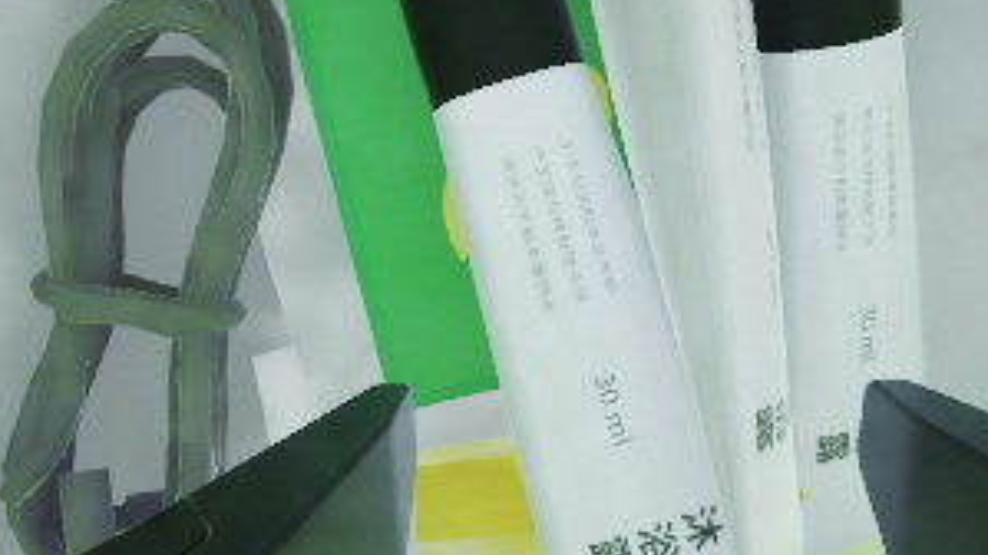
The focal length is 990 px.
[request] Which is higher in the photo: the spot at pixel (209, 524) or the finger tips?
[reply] the finger tips
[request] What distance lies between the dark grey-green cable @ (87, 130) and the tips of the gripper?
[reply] about 10 cm
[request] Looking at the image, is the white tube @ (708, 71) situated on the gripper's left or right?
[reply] right
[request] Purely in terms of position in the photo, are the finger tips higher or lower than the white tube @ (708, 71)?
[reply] lower
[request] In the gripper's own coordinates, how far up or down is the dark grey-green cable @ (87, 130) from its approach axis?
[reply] 2 cm up
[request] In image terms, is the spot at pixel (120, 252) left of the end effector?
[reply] yes
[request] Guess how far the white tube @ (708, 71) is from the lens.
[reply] about 13 cm
